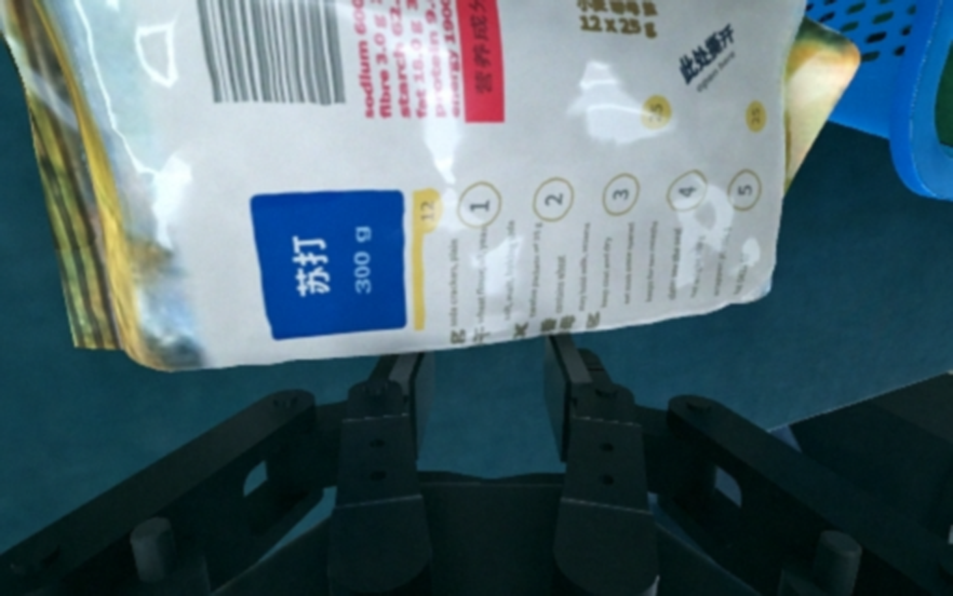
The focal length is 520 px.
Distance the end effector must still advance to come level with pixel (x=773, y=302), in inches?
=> Something like 7.5in.
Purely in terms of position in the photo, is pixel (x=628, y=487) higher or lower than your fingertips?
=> Pixel (x=628, y=487) is lower in the photo.
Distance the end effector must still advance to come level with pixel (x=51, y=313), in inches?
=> Something like 1.9in.
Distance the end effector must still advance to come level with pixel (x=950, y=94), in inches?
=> Something like 2.4in.
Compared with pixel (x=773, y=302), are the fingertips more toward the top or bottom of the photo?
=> The fingertips are nearer the bottom of the photo than pixel (x=773, y=302).
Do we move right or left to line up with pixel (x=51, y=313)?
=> Easy: left.
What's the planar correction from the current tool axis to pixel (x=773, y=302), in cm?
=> Go 18.9cm to the right and 3.7cm down.
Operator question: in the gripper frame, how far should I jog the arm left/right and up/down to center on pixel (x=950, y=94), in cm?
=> It's 16.5cm to the right and 8.2cm up.
